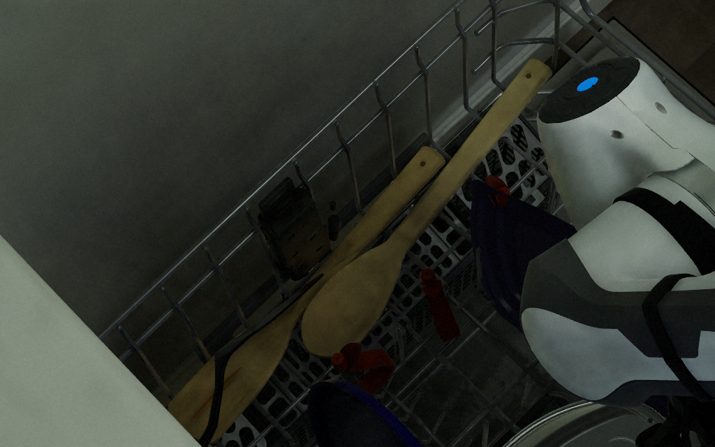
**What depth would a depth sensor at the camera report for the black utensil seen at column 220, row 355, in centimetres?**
Estimated at 144 cm.

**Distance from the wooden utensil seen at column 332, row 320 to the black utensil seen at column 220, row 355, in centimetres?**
Approximately 10 cm.

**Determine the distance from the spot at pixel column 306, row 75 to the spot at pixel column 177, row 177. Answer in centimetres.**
Close to 15 cm.

